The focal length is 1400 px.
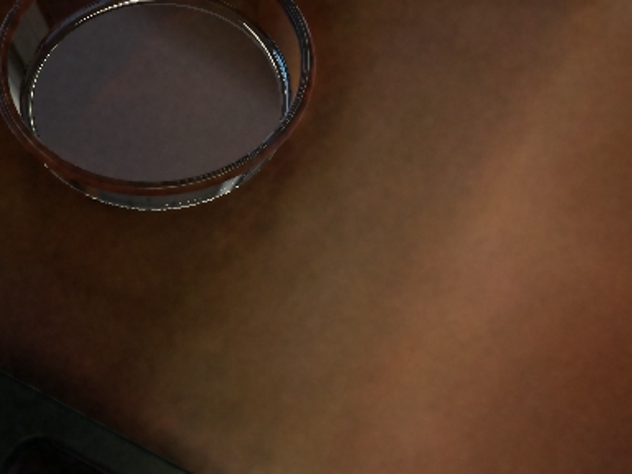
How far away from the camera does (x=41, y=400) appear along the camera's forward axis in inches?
9.85

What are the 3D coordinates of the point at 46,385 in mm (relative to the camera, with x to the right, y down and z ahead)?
(-52, 29, 268)

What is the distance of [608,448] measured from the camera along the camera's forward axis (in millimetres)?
268

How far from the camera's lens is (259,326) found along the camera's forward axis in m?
0.277

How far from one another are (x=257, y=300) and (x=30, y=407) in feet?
0.173

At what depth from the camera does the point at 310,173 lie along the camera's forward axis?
0.972ft

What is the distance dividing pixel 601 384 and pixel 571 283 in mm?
23

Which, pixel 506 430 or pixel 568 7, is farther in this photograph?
pixel 568 7

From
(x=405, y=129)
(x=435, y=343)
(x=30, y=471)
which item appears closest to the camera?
(x=30, y=471)

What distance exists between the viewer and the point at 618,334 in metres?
0.281

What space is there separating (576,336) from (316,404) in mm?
54

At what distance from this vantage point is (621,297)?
285mm

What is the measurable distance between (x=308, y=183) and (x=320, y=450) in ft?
0.197

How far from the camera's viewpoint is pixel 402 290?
0.283 meters

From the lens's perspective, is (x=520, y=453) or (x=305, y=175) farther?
(x=305, y=175)

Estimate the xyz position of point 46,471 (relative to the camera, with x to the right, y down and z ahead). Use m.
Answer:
(-0.050, 0.044, 0.259)

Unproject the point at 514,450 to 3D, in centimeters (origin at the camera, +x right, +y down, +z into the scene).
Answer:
(3.8, 4.0, 26.7)

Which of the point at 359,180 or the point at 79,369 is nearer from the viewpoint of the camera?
the point at 79,369

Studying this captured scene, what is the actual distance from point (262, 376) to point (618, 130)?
0.098m

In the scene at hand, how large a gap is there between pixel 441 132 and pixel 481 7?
0.121ft

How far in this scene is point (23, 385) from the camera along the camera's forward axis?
25.2 cm

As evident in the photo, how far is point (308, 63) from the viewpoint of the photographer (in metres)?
0.292

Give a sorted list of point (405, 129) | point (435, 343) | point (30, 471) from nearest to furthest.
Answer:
point (30, 471) < point (435, 343) < point (405, 129)
